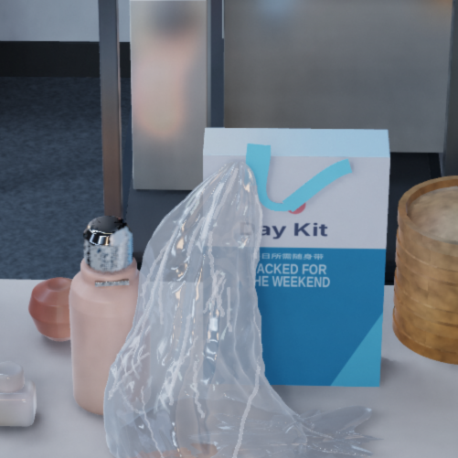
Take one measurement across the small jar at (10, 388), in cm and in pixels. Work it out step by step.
Physical size ≈ 6.7 cm
Endpoints: (10, 361), (10, 425)
Size in pixels = 425 - 361 = 64 px
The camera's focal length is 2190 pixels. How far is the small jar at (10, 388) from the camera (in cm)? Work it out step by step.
Depth = focal length × physical size / size in pixels = 2190 × 6.7 / 64 = 229.3 cm
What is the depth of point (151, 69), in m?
2.889
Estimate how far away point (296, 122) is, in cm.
304.5
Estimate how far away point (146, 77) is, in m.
2.894
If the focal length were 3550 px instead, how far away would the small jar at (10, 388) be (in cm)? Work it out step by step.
Depth = focal length × physical size / size in pixels = 3550 × 6.7 / 64 = 371.6 cm
